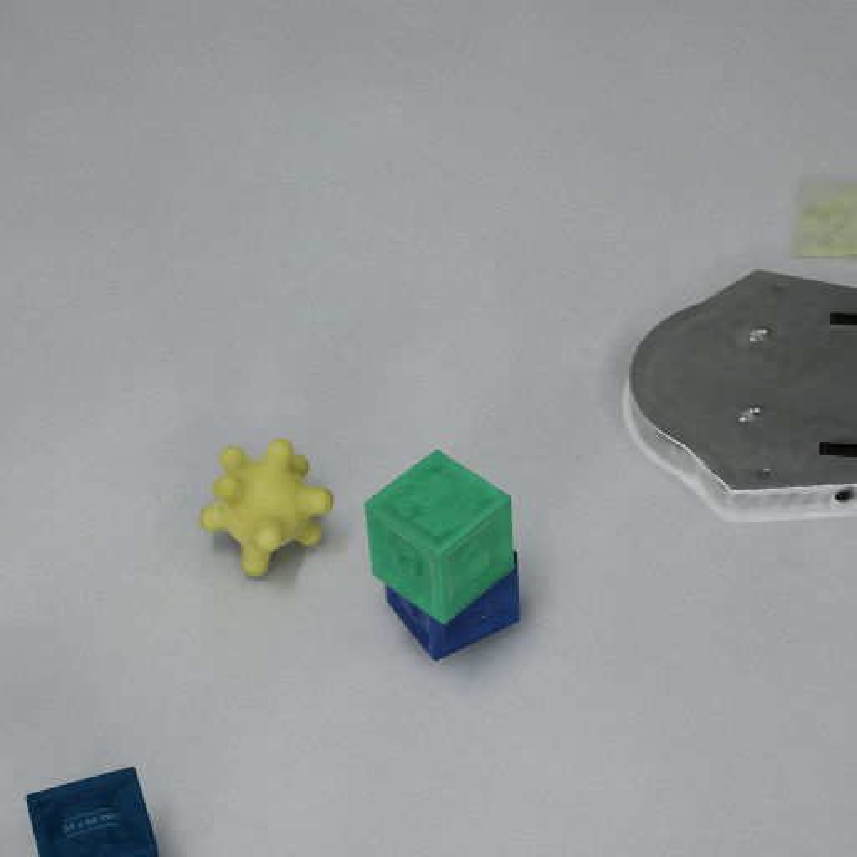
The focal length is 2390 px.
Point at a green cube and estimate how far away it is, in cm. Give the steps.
Location: (420, 533)
Opposite edges: (395, 478), (486, 590)
Apparent size = √((486 − 395)² + (590 − 478)²) = 144 px
Physical size ≈ 7.5 cm
Distance = focal length × physical size ÷ apparent size = 2390 × 7.5 ÷ 144 = 124.5 cm
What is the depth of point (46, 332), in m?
1.48
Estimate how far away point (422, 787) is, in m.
1.21
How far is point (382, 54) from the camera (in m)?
1.68
